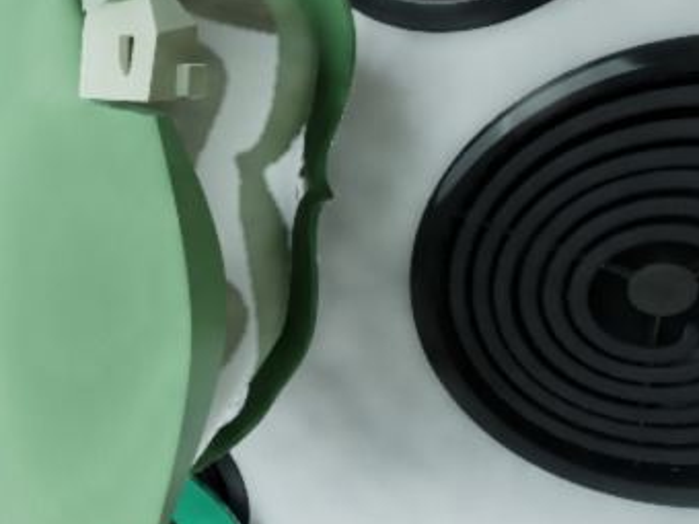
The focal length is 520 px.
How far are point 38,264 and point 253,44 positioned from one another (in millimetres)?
94

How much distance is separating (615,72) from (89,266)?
0.255 metres

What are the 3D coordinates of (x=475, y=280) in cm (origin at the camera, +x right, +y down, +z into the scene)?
(6.6, 1.1, 31.4)

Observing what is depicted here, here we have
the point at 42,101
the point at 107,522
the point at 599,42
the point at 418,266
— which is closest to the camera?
the point at 42,101

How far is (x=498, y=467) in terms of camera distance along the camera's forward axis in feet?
1.168

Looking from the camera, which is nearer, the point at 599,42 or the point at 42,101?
the point at 42,101

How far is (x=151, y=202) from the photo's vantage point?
0.314 feet

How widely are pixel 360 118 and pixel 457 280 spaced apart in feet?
0.360

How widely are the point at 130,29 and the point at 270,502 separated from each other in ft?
1.393

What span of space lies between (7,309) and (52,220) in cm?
2.8

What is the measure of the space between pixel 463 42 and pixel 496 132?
0.163ft

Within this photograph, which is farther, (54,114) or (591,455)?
(591,455)

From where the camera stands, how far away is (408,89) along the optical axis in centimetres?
29.9

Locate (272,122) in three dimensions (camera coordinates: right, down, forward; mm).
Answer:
(-33, -56, 205)

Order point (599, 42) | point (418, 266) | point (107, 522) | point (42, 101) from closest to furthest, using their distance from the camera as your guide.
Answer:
point (42, 101)
point (107, 522)
point (599, 42)
point (418, 266)

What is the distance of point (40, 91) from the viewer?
0.088 metres

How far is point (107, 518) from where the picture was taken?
127 mm

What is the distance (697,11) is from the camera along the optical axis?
0.258 meters

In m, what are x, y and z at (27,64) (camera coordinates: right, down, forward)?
(-0.059, -0.036, 0.086)

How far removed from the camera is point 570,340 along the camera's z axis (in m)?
0.310

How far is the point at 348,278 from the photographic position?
34.5 cm

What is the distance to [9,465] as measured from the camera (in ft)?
0.422

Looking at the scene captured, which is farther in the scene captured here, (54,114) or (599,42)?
(599,42)
